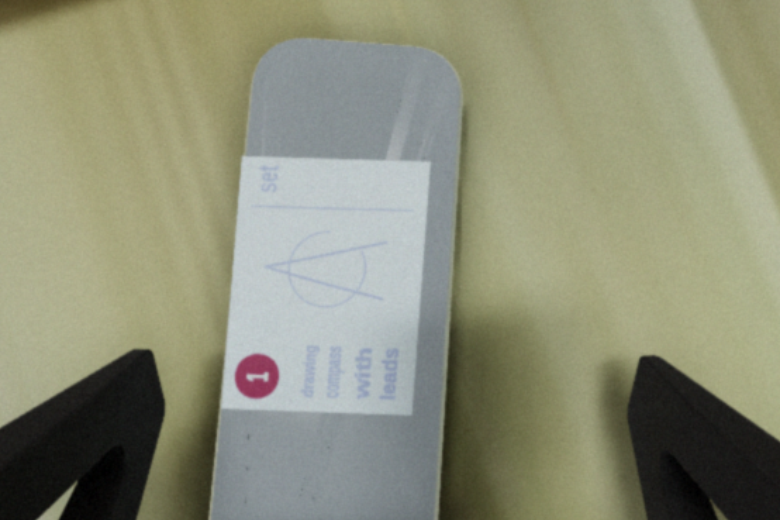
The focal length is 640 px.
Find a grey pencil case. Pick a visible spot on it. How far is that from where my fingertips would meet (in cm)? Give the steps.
Where the fingertips would meet: at (397, 380), depth ~ 10.8 cm
Grey pencil case: at (366, 202), depth ~ 12.6 cm
Forward = object depth - fingertip depth = 12.6 - 10.8 = 1.8 cm
Right of the fingertips ~ -0.7 cm
Down from the fingertips ~ -3.0 cm
Total distance = sqrt(forward**2 + right**2 + down**2) = sqrt(1.8**2 + (-0.7)**2 + (-3.0)**2) = 3.6 cm
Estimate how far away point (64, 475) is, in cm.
8.0
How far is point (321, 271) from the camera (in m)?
0.124
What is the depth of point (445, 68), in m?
0.130
